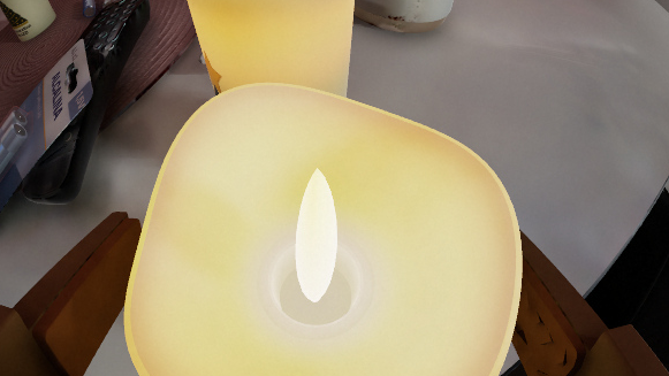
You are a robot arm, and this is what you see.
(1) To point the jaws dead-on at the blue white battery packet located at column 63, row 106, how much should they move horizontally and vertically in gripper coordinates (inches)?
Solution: 5.7 to the left and 0.7 up
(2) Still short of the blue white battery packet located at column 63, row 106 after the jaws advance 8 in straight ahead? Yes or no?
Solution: No
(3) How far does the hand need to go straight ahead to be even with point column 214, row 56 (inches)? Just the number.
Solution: 1.8
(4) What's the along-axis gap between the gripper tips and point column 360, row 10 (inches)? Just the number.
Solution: 8.4
